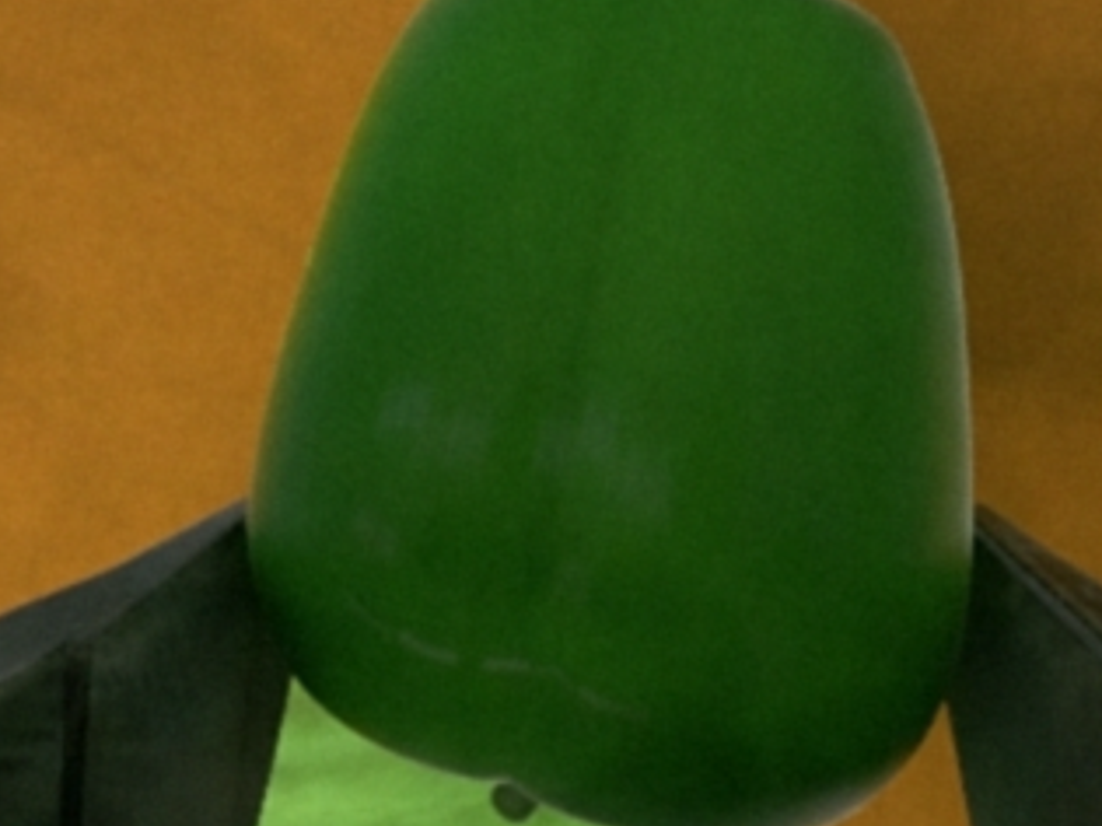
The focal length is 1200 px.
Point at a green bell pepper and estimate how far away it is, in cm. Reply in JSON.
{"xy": [690, 316], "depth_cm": 10.4}
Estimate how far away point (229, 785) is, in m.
0.129
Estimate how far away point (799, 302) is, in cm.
10.5
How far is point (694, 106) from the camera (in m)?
0.107
